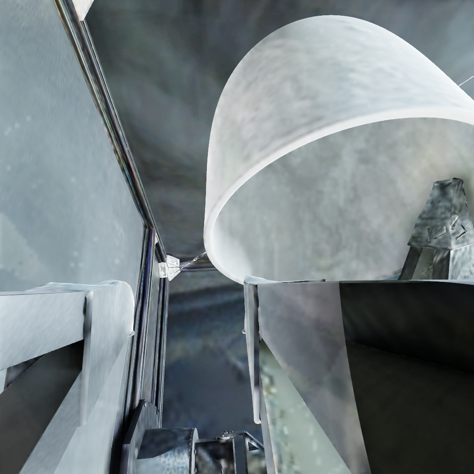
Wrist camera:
TCP delta to the spot at column 73, row 59: left: 17.4 centimetres / up: 14.9 centimetres / forward: 31.6 centimetres
axial distance tip to the spot at column 198, row 43: 37.3 centimetres
the spot at column 77, row 186 distance along gripper axis: 27.1 centimetres
the spot at column 77, row 186 lateral offset from jaws: left: 16.6 centimetres
the spot at column 77, row 186 vert. offset from the tool axis, wrist cam: up: 0.9 centimetres
Cam view up-or-down from the gripper's centerline for the spot at column 198, row 43: up
